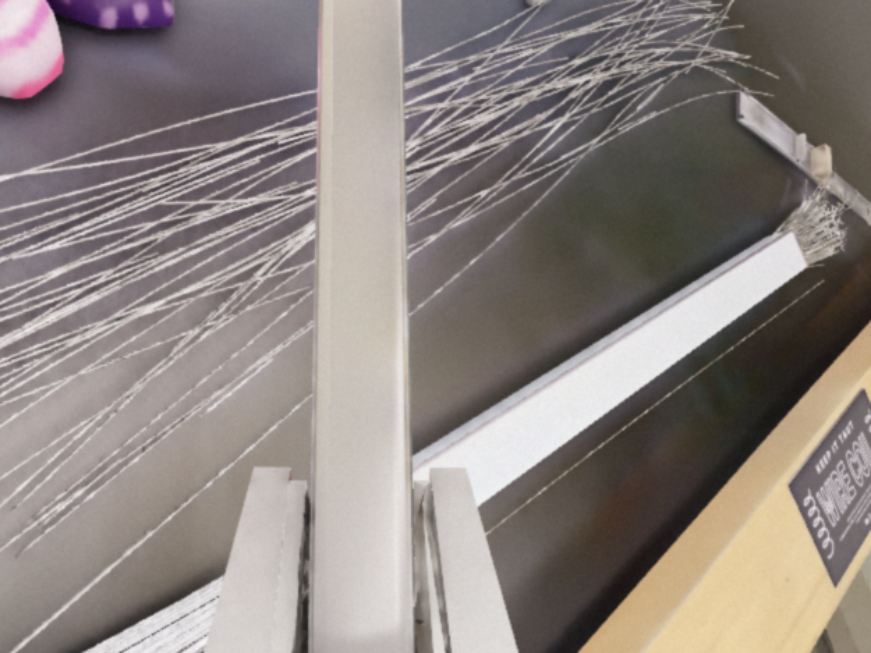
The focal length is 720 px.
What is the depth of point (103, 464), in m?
0.214
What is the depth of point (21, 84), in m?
0.209
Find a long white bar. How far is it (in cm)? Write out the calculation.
Location: (587, 373)
Endpoints: (593, 344), (626, 398)
Apparent size = √((626 - 593)² + (398 - 344)²) = 63 px
Real size ≈ 2.9 cm
Depth = focal length × real size / apparent size = 720 × 2.9 / 63 = 33.1 cm
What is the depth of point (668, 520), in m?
0.345
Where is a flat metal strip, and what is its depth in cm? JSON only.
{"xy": [768, 127], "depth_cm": 47.5}
